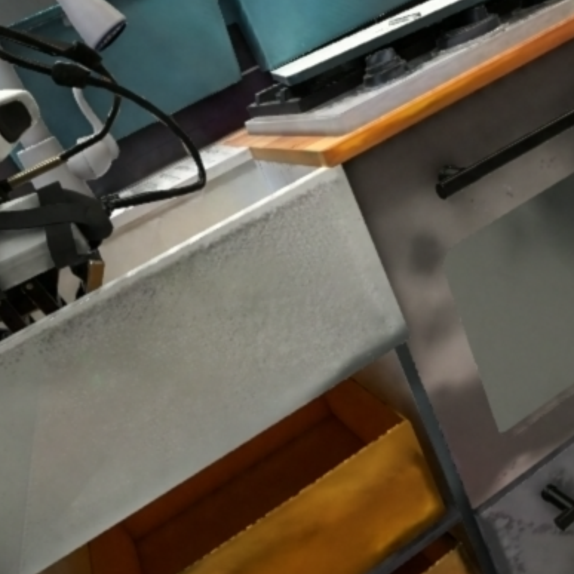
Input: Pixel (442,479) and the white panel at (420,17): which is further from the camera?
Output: pixel (442,479)
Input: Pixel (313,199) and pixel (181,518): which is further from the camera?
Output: pixel (181,518)
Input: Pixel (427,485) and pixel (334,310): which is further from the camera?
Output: pixel (427,485)
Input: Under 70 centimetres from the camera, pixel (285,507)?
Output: yes
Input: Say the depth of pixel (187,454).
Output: 42.6 centimetres
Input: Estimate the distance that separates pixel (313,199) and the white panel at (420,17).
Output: 16.8 centimetres
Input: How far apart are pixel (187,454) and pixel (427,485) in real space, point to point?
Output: 23.7 centimetres
